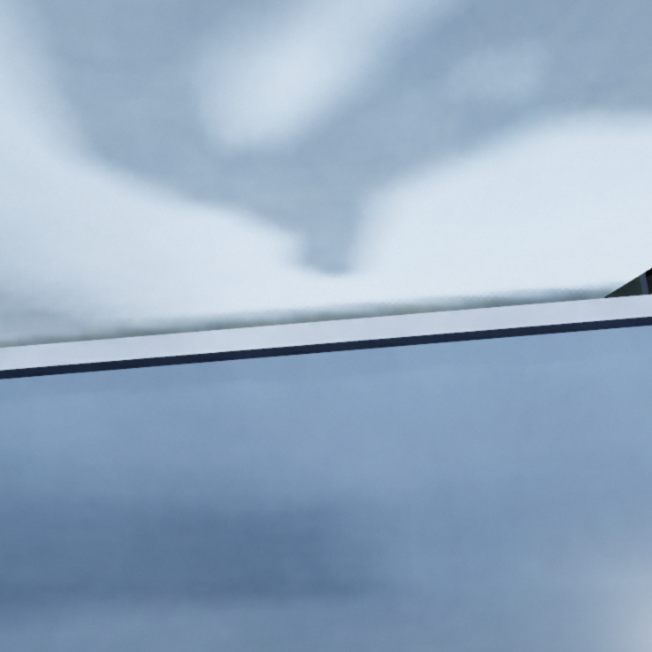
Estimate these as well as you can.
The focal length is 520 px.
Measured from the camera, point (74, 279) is 119 millimeters away.
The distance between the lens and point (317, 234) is 102 millimeters.
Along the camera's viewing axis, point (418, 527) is 145 millimeters out.
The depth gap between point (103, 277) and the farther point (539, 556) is 22 millimeters.
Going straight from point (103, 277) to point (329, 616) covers 108 millimeters.
